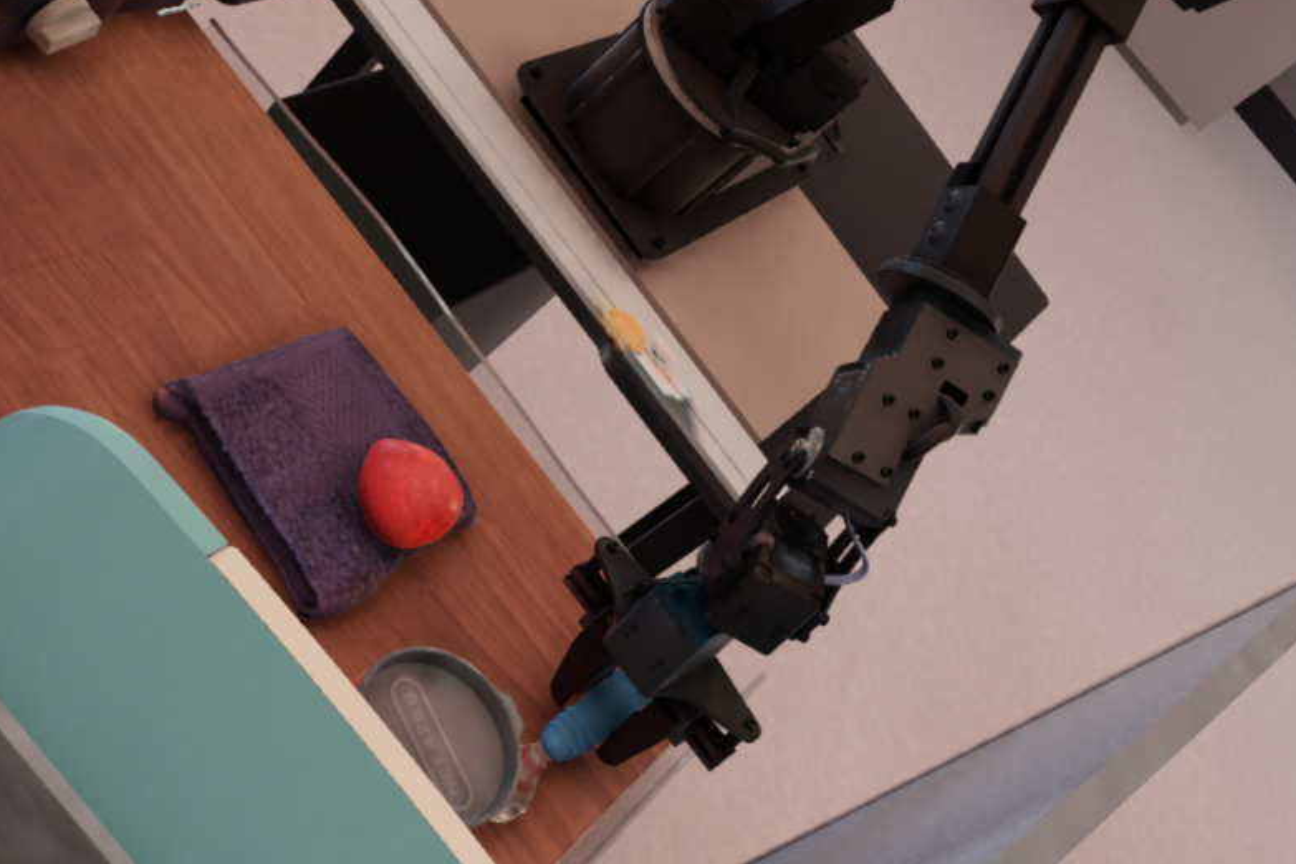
Find the true width of the red rounded toy located at (411, 475).
41 mm wide.

